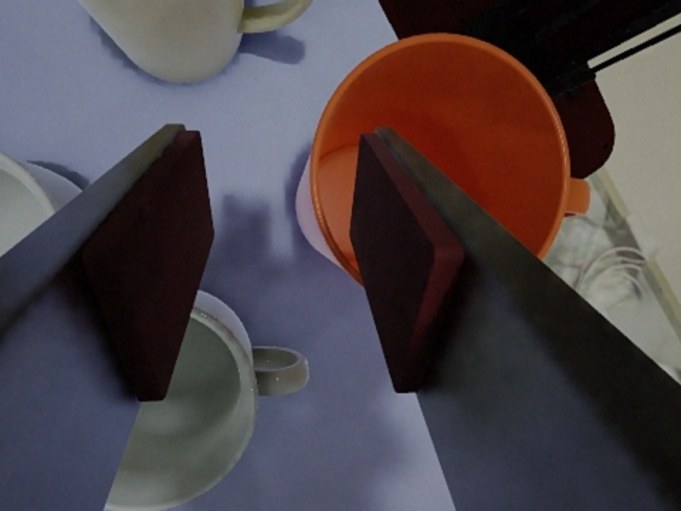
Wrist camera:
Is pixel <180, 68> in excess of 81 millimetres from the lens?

yes

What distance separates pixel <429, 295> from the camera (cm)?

I'd estimate 3.9 centimetres.

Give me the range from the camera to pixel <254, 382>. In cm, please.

13.8 centimetres from the camera.

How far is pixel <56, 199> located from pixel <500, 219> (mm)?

It comes to 172 millimetres.

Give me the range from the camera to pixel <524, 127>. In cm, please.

Looks like 12.6 centimetres.

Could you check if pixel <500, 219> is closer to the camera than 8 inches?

yes

